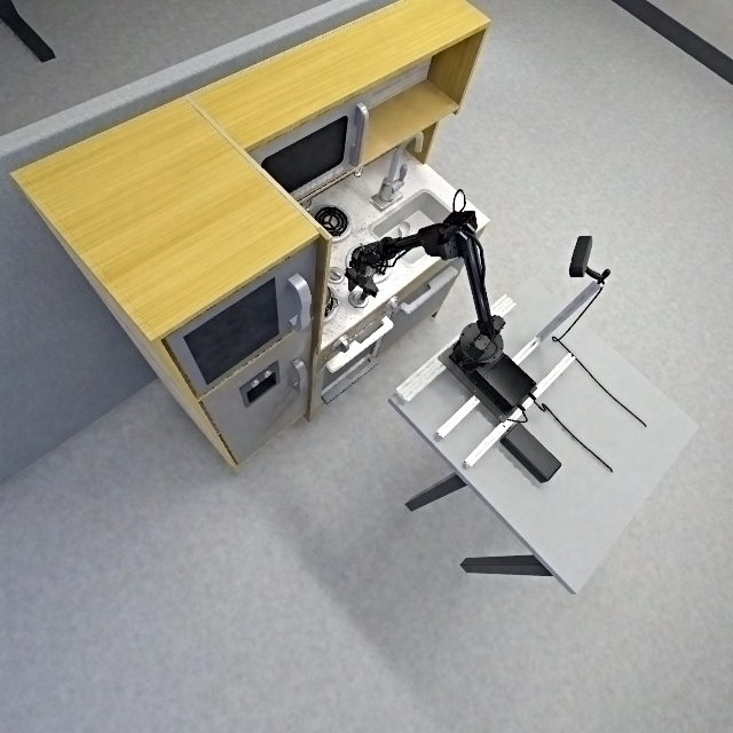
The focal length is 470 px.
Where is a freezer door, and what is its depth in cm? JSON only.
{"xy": [207, 335], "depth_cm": 74.5}
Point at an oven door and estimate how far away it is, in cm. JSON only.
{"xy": [332, 380], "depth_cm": 156.6}
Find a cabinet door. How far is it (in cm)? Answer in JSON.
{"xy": [423, 300], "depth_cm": 142.8}
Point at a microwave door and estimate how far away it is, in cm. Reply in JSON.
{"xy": [310, 150], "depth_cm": 95.1}
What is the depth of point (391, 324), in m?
1.379
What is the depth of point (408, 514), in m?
1.633
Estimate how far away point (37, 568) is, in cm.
142.1
